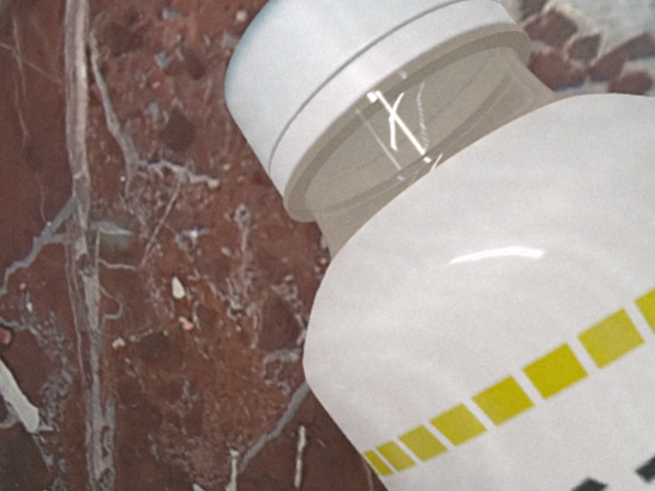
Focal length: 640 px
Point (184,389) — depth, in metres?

0.160 meters

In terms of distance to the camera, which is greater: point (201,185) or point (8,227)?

Point (8,227)

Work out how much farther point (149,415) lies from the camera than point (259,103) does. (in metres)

0.085 meters

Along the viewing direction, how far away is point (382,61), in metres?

0.073 meters

